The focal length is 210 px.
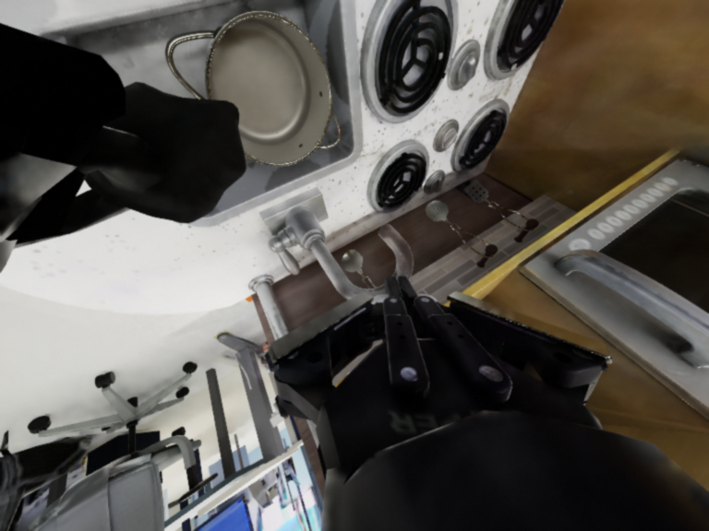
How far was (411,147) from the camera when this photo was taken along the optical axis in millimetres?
344

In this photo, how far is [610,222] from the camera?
241 millimetres

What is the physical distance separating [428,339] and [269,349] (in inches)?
2.65

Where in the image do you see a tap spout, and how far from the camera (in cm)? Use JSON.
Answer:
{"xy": [336, 277], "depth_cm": 25.4}

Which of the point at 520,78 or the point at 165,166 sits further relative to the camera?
the point at 520,78

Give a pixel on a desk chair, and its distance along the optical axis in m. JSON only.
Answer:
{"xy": [135, 503], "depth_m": 0.927}

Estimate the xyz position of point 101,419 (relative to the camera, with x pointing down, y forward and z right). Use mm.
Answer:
(854, 1183, -1400)

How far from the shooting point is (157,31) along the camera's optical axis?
19.4 cm

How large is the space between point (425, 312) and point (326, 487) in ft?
0.258

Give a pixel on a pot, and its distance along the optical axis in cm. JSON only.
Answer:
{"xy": [266, 100], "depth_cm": 26.8}

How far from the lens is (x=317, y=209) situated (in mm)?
327

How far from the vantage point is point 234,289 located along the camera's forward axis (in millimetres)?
379

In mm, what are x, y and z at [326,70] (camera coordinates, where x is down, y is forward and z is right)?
(-208, 229, -30)

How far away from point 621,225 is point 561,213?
0.221 metres

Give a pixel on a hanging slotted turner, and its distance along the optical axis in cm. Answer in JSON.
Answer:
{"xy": [480, 192], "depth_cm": 41.7}

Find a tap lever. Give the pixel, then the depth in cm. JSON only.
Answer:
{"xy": [280, 241], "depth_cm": 29.3}

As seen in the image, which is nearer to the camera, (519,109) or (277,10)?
(277,10)

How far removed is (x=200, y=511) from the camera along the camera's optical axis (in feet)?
3.345

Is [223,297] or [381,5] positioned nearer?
[381,5]

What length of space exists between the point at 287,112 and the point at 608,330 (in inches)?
16.42

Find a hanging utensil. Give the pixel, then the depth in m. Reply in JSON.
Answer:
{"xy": [432, 217], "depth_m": 0.405}

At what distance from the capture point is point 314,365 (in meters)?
0.077

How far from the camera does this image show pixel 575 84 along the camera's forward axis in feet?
1.116
